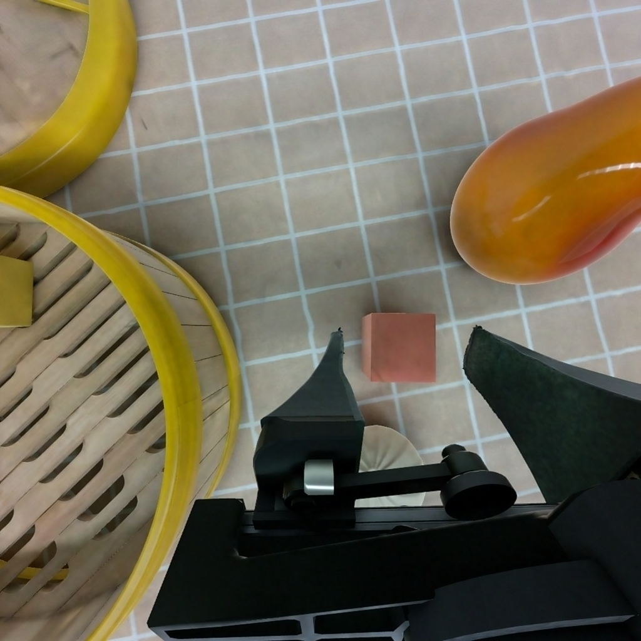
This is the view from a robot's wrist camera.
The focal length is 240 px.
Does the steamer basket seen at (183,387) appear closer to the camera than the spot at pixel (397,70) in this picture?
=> Yes.
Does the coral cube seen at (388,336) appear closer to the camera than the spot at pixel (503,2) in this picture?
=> Yes.
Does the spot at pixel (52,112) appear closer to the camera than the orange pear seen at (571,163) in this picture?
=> No.
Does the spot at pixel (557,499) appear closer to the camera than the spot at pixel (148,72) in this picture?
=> Yes.
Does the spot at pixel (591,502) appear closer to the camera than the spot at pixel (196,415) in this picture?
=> Yes.
